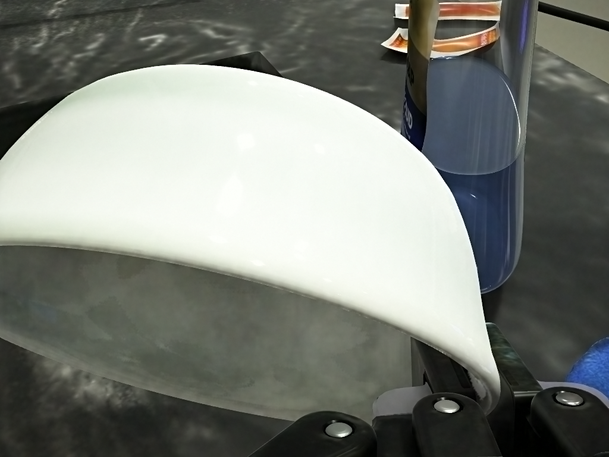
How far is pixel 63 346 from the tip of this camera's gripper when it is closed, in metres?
0.098

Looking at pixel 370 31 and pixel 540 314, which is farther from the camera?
pixel 370 31

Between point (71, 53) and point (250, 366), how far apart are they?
1.399 ft

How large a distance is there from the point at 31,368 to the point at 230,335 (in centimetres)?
12.7

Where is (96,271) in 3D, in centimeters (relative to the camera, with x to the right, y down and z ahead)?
(-5.5, 1.1, 19.1)

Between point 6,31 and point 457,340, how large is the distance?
59.1cm

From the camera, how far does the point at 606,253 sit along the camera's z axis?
1.065 ft

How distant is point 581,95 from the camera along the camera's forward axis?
44.5 cm

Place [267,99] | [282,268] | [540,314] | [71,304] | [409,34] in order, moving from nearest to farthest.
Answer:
1. [282,268]
2. [267,99]
3. [71,304]
4. [409,34]
5. [540,314]

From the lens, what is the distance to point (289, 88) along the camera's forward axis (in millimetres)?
125

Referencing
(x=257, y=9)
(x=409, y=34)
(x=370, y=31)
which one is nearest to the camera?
(x=409, y=34)

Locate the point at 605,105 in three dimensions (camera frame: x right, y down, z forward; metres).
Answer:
(0.181, -0.074, 0.433)

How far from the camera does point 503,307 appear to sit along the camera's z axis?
30.1 cm

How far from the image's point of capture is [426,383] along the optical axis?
14.0cm

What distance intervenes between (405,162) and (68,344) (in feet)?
0.351

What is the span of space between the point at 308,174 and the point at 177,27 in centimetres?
50.7

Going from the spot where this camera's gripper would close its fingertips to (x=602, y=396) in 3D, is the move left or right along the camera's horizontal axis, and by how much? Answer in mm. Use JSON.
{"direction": "right", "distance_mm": 21}

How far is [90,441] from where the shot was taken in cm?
26.1

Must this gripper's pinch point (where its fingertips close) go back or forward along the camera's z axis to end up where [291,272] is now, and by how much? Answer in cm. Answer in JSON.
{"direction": "back", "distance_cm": 6.7}

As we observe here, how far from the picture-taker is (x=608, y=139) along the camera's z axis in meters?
0.402

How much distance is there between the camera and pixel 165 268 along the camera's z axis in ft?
0.666

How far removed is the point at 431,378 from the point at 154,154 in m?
0.069

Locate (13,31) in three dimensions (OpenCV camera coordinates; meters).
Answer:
(-0.244, -0.165, 0.603)

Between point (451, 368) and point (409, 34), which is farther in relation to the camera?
point (409, 34)

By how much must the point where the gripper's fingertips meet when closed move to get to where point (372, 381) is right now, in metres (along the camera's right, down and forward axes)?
(-0.017, 0.009, 0.020)

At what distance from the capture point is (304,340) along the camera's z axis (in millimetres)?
202

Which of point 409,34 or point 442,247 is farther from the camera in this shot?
point 409,34
